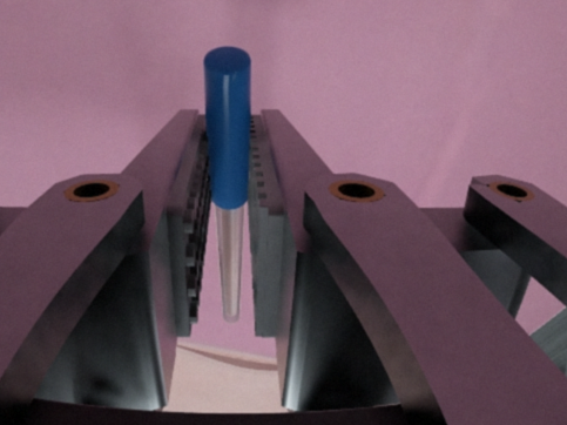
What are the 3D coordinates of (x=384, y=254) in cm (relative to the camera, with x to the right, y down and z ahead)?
(0.8, 0.3, 3.5)

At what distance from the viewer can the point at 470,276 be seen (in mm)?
32

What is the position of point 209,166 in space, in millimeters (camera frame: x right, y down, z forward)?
(-16, -10, 96)

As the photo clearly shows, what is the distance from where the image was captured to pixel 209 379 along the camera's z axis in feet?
1.146

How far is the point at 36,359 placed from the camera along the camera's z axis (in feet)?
0.078

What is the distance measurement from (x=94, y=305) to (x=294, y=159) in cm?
3.9

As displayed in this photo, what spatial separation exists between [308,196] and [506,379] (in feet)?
0.090

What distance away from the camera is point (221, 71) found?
0.240 ft

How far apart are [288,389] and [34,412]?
35 mm

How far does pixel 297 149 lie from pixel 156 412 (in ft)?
0.183

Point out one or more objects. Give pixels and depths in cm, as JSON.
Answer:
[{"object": "thermometer", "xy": [227, 74], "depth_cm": 7.3}]

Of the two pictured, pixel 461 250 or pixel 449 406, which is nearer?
pixel 449 406

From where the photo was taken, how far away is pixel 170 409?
445 mm

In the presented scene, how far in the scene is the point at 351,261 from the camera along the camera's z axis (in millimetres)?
34

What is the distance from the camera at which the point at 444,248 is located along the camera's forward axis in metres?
0.036

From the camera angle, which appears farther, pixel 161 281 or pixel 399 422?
pixel 161 281

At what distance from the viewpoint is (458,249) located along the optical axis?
0.045 metres
